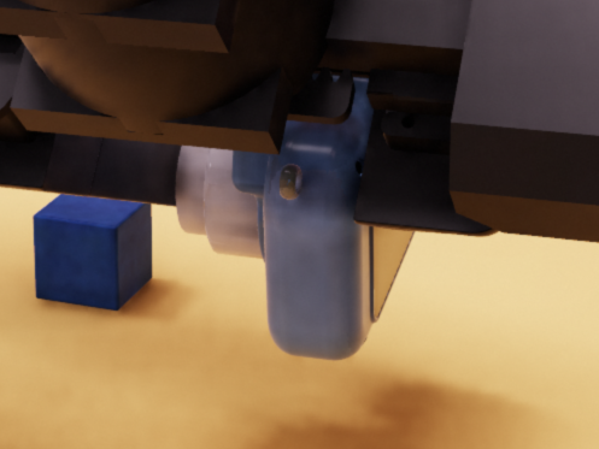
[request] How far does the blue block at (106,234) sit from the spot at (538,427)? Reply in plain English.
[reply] It comes to 5.1 inches.
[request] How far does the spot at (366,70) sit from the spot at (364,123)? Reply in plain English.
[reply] It comes to 1.8 inches.
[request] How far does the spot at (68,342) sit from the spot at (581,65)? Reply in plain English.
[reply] It comes to 9.2 inches.
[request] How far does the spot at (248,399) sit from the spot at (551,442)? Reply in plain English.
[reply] It comes to 3.0 inches.
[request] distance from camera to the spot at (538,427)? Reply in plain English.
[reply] It's about 20.5 inches away.
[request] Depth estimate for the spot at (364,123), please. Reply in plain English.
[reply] The spot at (364,123) sits about 17.4 inches away.
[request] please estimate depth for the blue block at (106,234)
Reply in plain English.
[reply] The camera is 22.5 inches from the blue block at (106,234).
